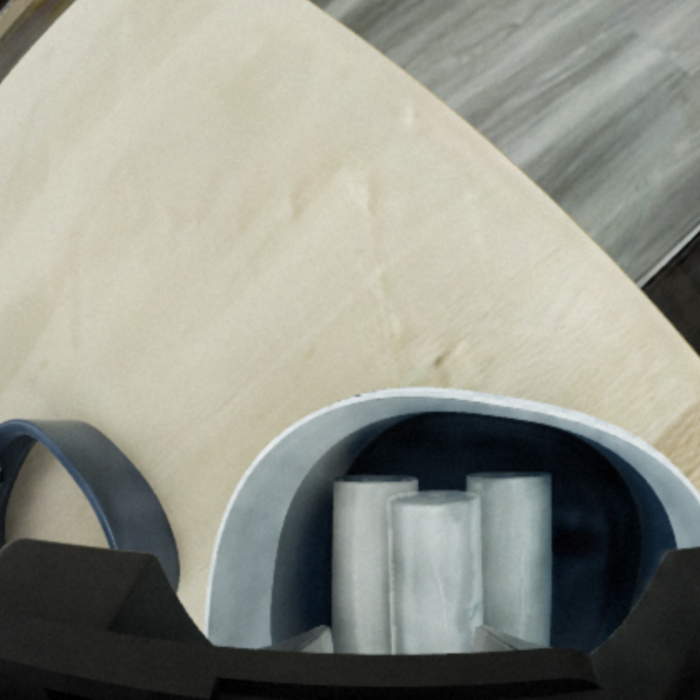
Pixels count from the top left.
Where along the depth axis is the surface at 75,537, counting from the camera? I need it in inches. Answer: The camera is 10.6 in from the surface at 75,537.
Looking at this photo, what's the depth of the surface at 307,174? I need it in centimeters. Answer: It's about 25.6 cm away.
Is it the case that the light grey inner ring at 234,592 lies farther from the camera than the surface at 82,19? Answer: No
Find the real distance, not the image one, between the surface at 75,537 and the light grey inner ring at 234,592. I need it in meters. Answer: About 0.181 m apart.
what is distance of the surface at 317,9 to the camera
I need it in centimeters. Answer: I'd estimate 27.2 cm.
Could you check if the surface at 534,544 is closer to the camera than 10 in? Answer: Yes
